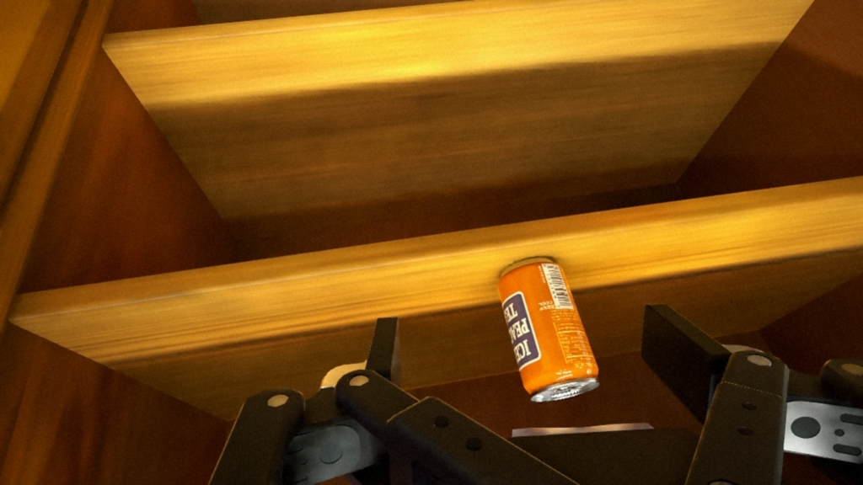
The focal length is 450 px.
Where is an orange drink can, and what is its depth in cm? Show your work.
Location: (537, 313)
Endpoints: (527, 259), (566, 397)
Apparent size = sqrt((566 - 527)^2 + (397 - 259)^2) = 143 px
Physical size: about 11.6 cm
Distance from the camera = focal length * physical size / apparent size = 450 * 11.6 / 143 = 36.5 cm
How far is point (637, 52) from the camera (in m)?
0.608
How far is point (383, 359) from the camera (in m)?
0.125
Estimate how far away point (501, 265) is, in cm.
37.9
